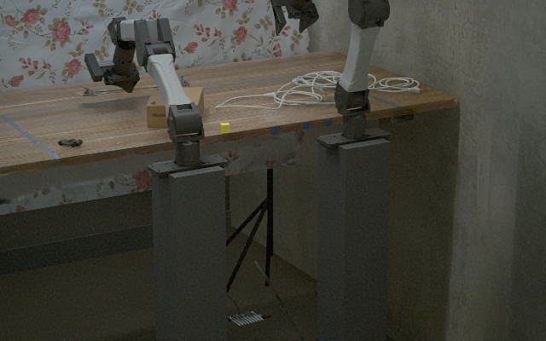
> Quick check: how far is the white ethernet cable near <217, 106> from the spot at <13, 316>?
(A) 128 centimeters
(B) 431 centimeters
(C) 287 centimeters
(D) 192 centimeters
(A) 128 centimeters
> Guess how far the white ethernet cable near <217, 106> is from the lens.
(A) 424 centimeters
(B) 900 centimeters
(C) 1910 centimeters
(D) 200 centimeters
(A) 424 centimeters
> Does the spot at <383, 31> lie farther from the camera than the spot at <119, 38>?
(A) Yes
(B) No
(A) Yes
